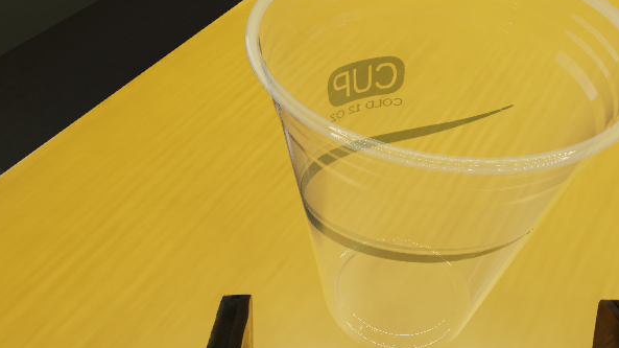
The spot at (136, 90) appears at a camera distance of 31.1 cm.
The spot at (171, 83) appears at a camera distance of 31.5 cm.
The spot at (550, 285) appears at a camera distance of 23.1 cm.
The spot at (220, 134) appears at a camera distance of 28.8 cm.
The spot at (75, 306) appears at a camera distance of 22.1 cm.
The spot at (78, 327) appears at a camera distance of 21.5 cm.
